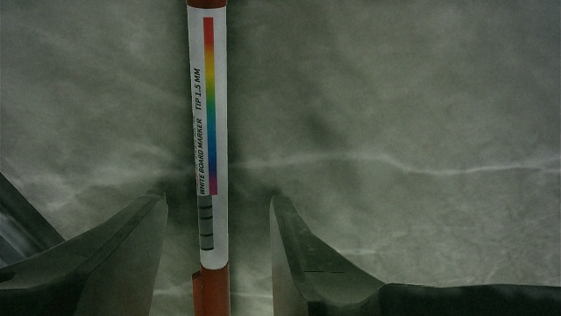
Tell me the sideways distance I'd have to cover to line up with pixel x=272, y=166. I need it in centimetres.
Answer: 1.8 right
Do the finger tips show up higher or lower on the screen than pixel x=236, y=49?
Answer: lower
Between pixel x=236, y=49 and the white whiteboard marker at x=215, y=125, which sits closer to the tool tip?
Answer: white whiteboard marker at x=215, y=125
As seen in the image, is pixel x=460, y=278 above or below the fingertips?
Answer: below
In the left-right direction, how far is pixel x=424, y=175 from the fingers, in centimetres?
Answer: 7.2 right
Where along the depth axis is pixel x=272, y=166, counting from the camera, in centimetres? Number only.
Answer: 15.0
